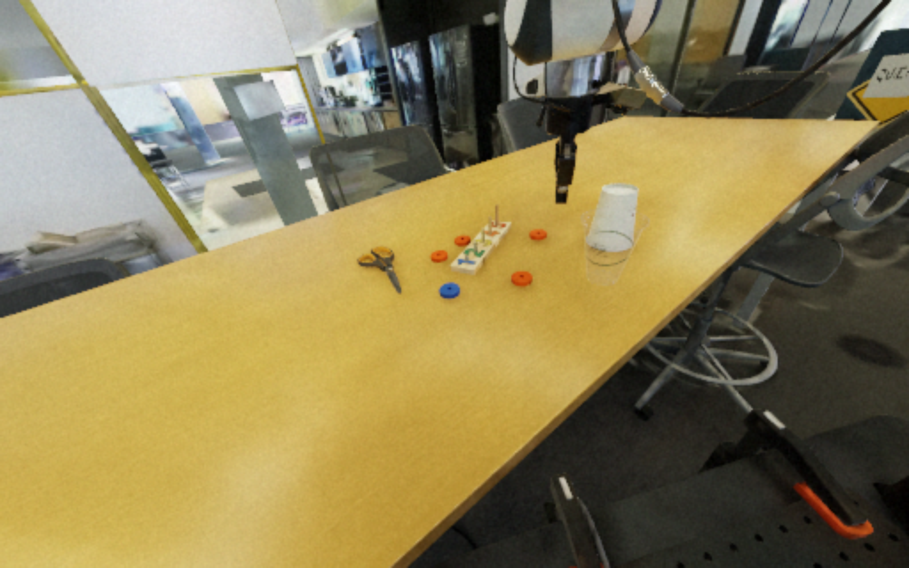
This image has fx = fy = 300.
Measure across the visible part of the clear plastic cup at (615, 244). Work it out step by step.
Actual size ≈ 12.4 cm
Edges: (615, 208), (615, 283)
Apparent size = 283 - 208 = 75 px
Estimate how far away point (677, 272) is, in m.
0.506
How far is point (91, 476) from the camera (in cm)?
33.8
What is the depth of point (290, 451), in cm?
33.3
